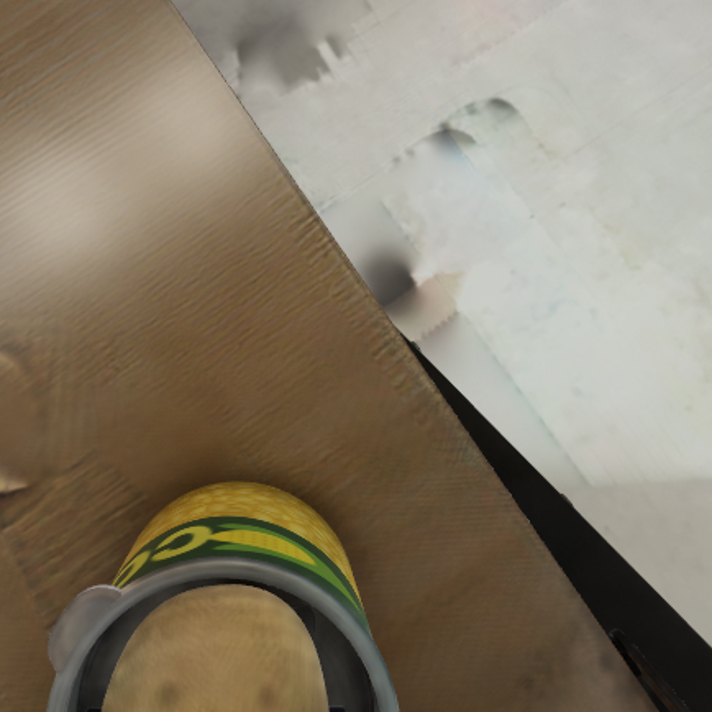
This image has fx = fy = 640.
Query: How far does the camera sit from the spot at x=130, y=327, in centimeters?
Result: That's 17.0 cm.
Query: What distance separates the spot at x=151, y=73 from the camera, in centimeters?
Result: Maybe 16.6 cm.
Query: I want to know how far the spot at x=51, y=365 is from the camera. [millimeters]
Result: It's 168 mm away.
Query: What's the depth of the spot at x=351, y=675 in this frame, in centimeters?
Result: Close to 13.4 cm.
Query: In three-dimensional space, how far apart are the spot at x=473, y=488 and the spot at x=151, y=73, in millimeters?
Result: Close to 145 mm.
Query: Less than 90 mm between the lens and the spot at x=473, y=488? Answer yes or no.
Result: No
